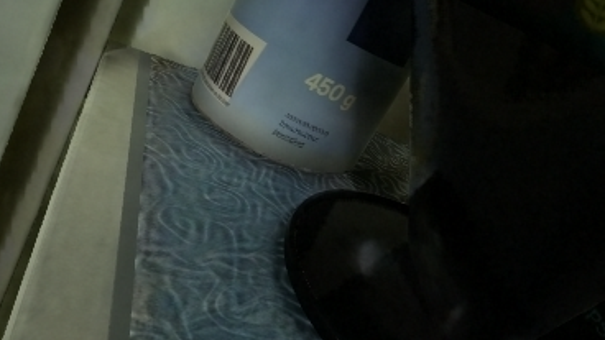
> Identify the one closer to the camera: the black container located at (471, 270) or the surface at (199, 56).
the black container located at (471, 270)
> the surface at (9, 38) further from lens than the surface at (92, 212)
yes
> What depth would a depth sensor at the camera report for the surface at (278, 50)? Use inches.
roughly 7.0 inches
> What distance separates the surface at (518, 316) from the camera? Use inches.
roughly 4.3 inches
> What's the spatial distance between the surface at (9, 38) and the black container located at (471, 270)? Use inches.
roughly 6.8 inches
